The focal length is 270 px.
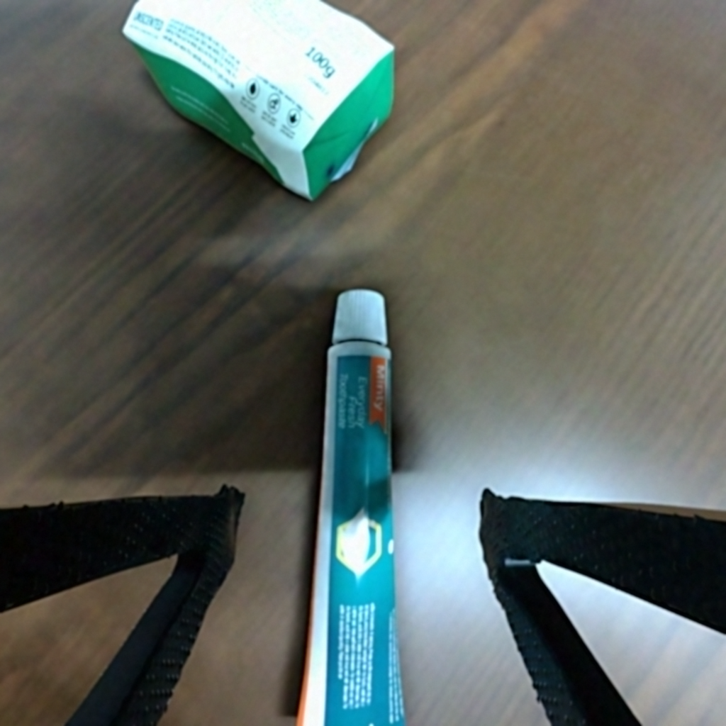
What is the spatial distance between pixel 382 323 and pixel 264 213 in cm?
7.3

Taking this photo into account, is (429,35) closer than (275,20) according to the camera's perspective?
No

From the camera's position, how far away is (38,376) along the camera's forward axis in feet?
0.34

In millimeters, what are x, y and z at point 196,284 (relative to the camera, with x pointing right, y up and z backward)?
(-68, 32, -110)

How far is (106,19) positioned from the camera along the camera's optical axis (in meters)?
0.13

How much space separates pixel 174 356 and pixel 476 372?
0.12 meters

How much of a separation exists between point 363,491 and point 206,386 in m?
0.07

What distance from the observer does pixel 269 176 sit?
4.62 inches

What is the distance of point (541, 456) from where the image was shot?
0.10m

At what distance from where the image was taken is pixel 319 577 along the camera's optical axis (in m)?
0.08

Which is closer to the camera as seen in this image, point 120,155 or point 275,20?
point 275,20

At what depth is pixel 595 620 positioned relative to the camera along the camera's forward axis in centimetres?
9.2

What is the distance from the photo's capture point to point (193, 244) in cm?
11.3

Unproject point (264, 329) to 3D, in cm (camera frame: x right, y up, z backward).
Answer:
(-3.9, 1.3, -10.7)

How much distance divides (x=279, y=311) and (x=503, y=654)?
14.4cm

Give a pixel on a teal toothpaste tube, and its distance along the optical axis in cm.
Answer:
(339,665), 7.5 cm

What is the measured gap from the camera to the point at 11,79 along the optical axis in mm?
125
